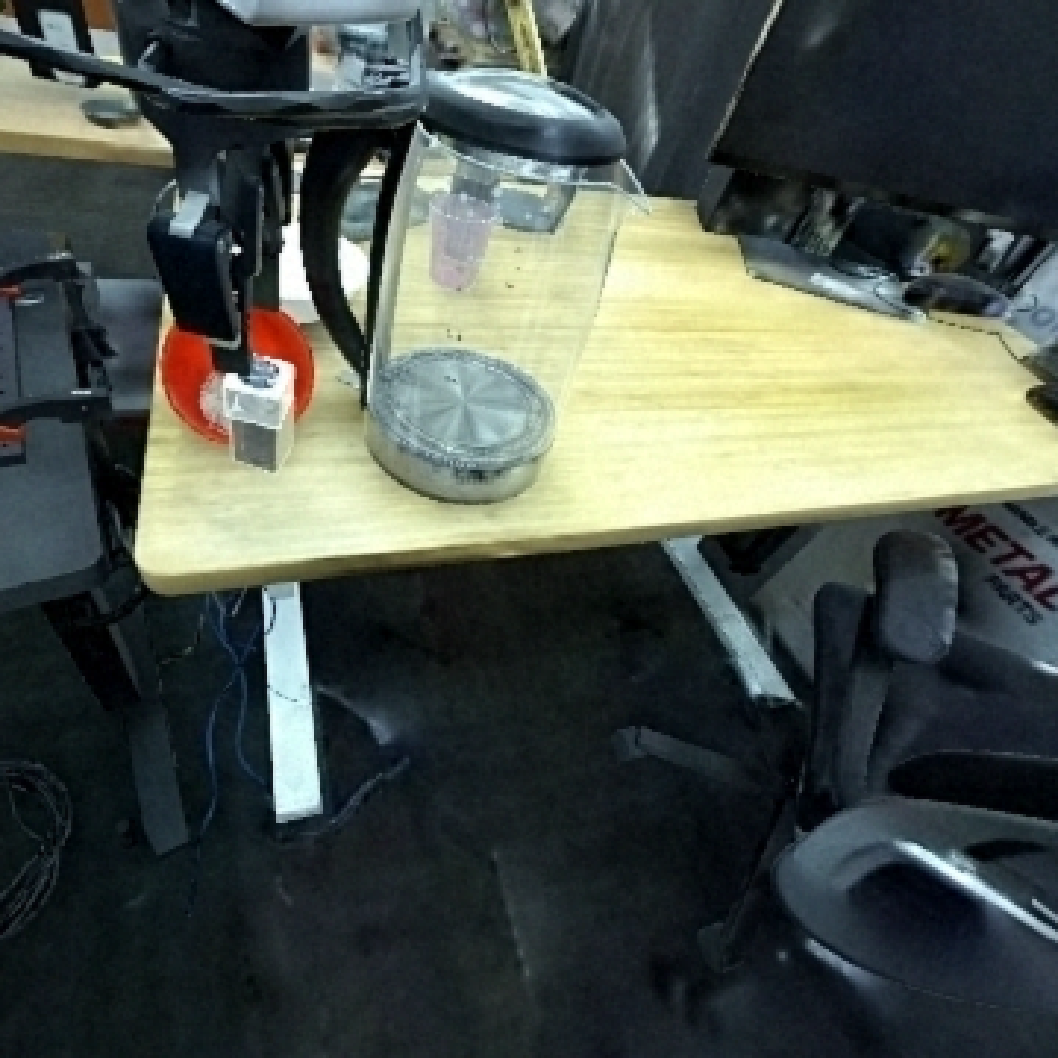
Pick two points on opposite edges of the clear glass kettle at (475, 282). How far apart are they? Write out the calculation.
Real size ~ 21.4 cm
Opposite edges: (300, 207), (590, 331)
Apparent size = sqrt((590 - 300)**2 + (331 - 207)**2) = 315 px
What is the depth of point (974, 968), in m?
0.396
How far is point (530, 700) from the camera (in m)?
1.186
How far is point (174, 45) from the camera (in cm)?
19.8
